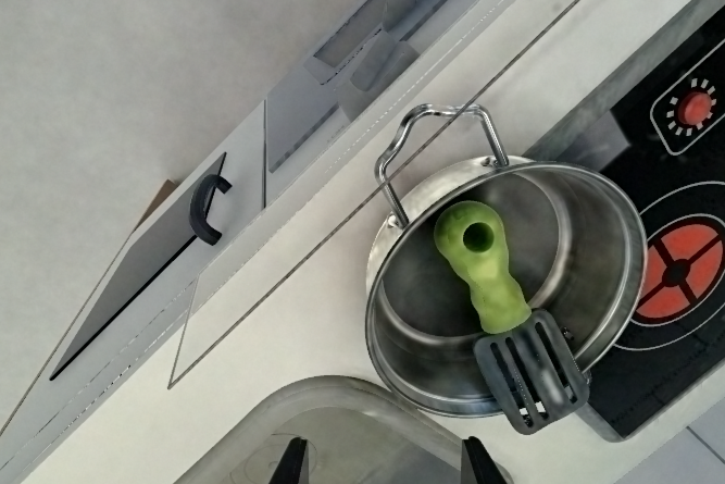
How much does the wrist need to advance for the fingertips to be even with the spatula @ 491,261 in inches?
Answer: 2.5
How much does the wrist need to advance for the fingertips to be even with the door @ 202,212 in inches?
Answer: 6.6
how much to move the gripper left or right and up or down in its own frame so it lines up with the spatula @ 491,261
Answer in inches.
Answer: right 1.5; up 0.8
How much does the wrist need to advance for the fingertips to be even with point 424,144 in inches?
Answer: 1.7
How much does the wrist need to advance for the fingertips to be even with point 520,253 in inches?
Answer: 3.7
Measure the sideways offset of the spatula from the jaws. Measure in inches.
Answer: right 1.5
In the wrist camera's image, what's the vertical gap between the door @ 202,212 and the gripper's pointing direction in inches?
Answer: up 0.7
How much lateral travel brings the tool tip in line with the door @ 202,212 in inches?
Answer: left 3.9
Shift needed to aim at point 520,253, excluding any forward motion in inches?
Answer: right 2.3; up 0.5
